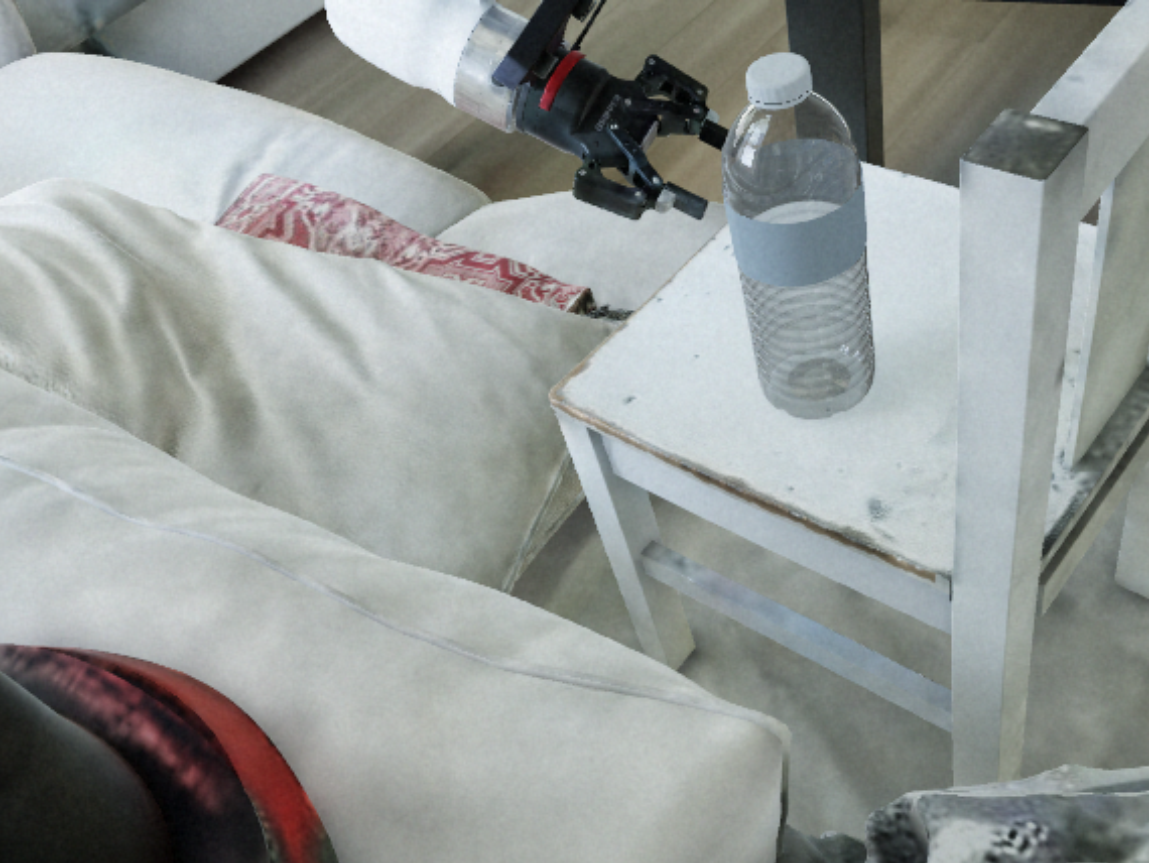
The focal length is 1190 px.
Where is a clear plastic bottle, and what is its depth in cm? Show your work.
Pixel: (799, 178)
Endpoints: (737, 270), (866, 245)
Size in pixels = √((866 - 737)² + (270 - 245)²) = 131 px
Actual size ≈ 6.2 cm
Distance = focal length × actual size / size in pixels = 1190 × 6.2 / 131 = 56.3 cm
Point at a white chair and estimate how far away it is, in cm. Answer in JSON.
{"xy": [990, 327], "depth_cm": 41.8}
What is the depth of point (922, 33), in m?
2.18
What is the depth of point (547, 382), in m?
0.92
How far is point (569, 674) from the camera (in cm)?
44.7
